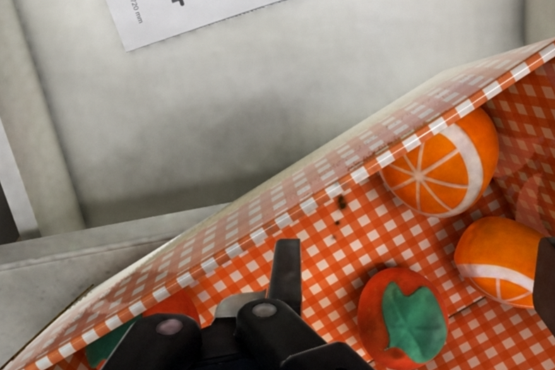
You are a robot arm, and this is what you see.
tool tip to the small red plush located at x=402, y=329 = 0.132 m.
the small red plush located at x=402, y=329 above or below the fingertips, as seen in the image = Below.
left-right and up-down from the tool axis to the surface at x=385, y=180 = 0.009 m right and 0.015 m down.
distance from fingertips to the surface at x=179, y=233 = 0.177 m.
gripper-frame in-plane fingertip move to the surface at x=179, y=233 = 0.097 m left and 0.051 m down.
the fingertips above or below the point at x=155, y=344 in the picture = Above.
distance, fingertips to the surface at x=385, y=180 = 0.125 m.
